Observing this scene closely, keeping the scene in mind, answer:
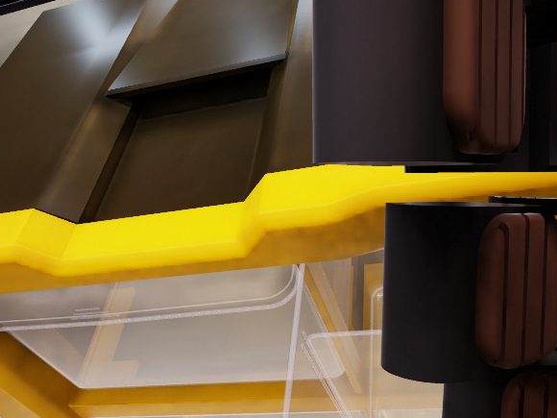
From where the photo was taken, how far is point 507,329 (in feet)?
0.214

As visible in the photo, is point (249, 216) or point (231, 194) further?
point (231, 194)

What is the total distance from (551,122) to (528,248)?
0.56 inches

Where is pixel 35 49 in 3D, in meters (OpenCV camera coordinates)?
(-0.099, -0.065, 0.239)

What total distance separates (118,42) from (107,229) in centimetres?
9.1

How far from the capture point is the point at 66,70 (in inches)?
8.51

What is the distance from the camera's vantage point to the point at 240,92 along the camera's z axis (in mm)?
194

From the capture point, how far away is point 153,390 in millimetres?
234

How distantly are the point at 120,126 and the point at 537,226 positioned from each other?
0.496ft

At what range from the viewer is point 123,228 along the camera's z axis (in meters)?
0.157

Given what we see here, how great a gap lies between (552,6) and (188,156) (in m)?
0.127

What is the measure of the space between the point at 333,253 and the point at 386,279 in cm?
6.7

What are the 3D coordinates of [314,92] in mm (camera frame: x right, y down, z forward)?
(3, -10, 50)

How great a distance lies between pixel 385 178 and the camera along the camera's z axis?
12.8cm

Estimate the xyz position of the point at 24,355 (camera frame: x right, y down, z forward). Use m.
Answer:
(-0.095, 0.055, 0.223)

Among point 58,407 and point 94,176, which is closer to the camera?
point 94,176

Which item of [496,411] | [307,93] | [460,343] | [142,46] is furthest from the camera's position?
[142,46]

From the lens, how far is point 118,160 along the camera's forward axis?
7.39 inches

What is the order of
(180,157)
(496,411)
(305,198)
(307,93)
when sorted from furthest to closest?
(180,157) → (307,93) → (305,198) → (496,411)

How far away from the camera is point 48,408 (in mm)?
233

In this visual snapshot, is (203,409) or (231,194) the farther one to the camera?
(203,409)

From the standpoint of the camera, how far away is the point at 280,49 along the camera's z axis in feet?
0.601
